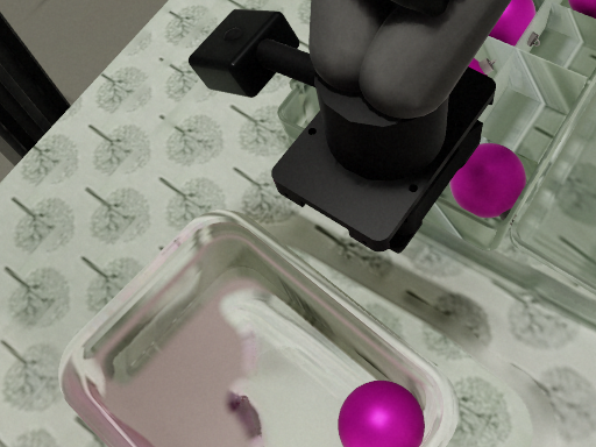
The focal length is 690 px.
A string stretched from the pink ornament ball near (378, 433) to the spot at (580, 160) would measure 10.0 inches.
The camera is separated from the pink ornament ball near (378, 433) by 16.4 inches.
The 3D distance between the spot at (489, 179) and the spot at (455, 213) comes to 1.3 inches.
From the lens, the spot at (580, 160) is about 19.9 inches away.
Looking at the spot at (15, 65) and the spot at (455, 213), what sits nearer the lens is the spot at (455, 213).
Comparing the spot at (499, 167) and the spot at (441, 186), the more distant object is the spot at (499, 167).
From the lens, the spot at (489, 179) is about 18.9 inches away.
